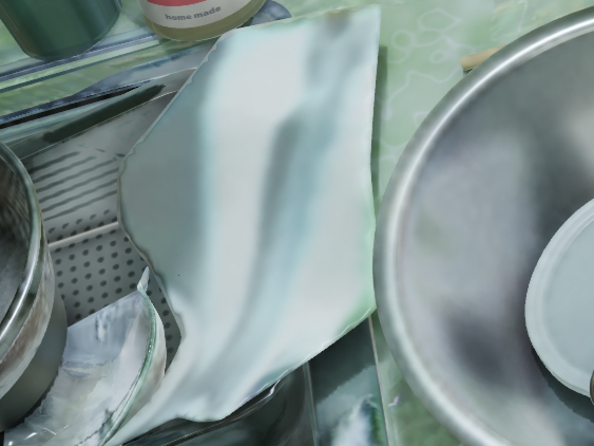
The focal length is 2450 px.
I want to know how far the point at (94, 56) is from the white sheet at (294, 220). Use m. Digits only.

0.197

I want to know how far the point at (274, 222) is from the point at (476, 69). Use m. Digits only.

0.131

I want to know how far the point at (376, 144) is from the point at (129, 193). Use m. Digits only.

0.126

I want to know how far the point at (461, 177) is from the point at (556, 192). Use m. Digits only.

0.053

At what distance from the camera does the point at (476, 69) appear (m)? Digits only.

1.111

